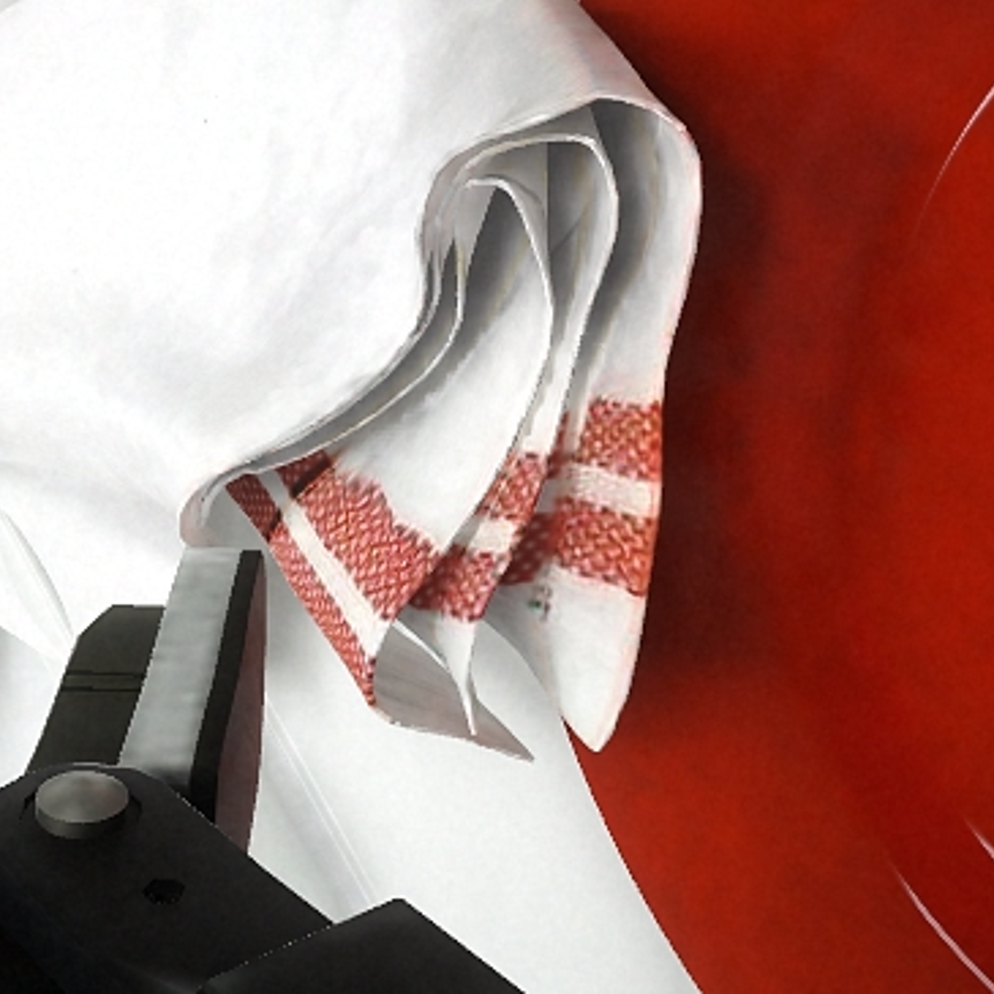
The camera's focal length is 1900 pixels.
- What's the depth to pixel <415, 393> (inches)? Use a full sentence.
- Pixel <415, 393> sits 10.2 in from the camera.
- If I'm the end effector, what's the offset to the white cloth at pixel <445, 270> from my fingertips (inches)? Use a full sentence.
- Expressed in the hand's own frame, the displacement to the white cloth at pixel <445, 270> is 1.0 in to the left, 0.2 in up and 3.6 in forward.
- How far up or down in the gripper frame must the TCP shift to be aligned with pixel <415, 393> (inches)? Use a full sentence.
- In the gripper frame, the vertical correction needed to align with pixel <415, 393> is 0.5 in down.
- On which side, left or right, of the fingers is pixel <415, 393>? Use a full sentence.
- To bring the tool in line with pixel <415, 393>, nudge it left.
